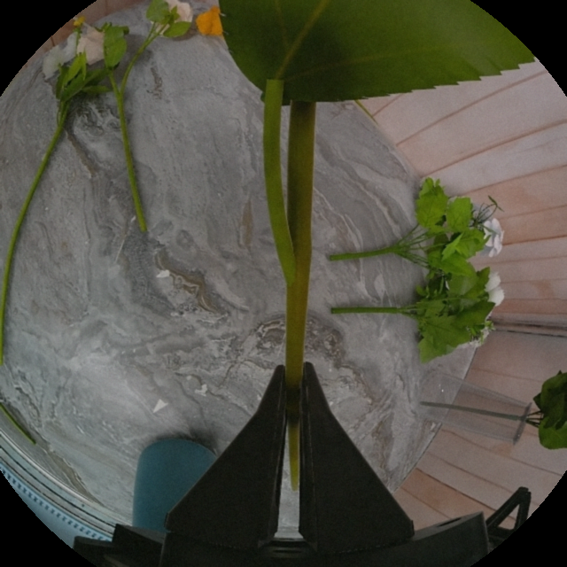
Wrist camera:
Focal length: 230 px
Quick one: depth of the surface at 190,524?
1: 4.4 centimeters
2: 1.5 centimeters
3: 2.6 centimeters
4: 7.5 centimeters

3

what is distance of the clear vase at pixel 480,409 to the camera
1: 21.4 centimeters
2: 42.3 centimeters

1

how far is it the clear vase at pixel 480,409 to the surface at 145,98
1: 175.6 centimeters
2: 59.4 centimeters
3: 34.5 centimeters
4: 102.1 centimeters

2

please estimate depth for the surface at 229,243
1: 12.9 centimeters
2: 21.9 centimeters

2

More than 40 centimeters between the camera and the surface at 78,338?
1: Yes
2: No

2

